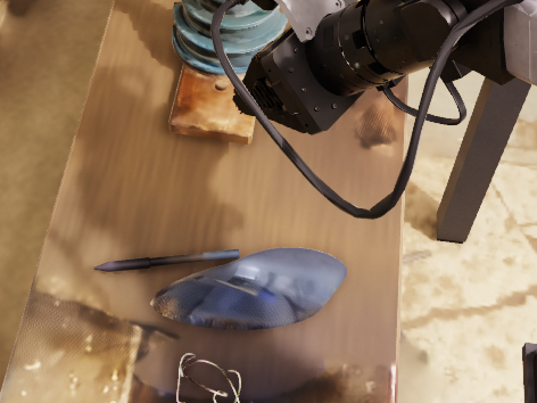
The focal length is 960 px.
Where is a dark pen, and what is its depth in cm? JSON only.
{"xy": [132, 262], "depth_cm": 82.4}
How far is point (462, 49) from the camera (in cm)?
53.0
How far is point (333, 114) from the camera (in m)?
0.656
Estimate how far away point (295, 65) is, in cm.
64.9
